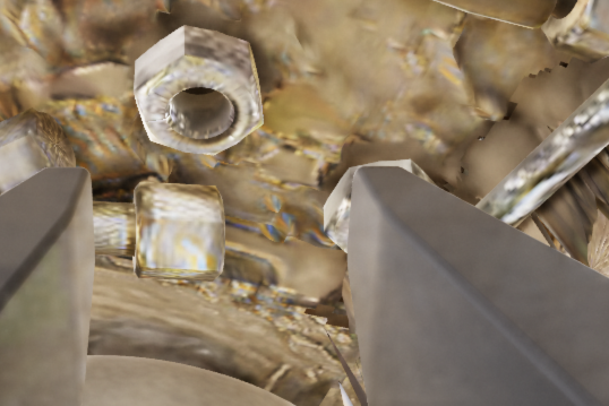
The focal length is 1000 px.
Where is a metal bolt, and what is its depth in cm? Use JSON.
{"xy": [3, 157], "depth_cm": 12.2}
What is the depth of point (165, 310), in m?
0.153
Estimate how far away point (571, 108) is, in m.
0.125
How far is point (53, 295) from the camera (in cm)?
7.2
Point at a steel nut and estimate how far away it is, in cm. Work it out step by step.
Pixel: (154, 96)
Endpoints: (182, 26), (211, 154)
Size in the image = sqrt((211 - 182)^2 + (154 - 26)^2) = 131 px
True size: about 1.6 cm
Depth = focal length * true size / size in the image = 1000 * 1.6 / 131 = 12.2 cm
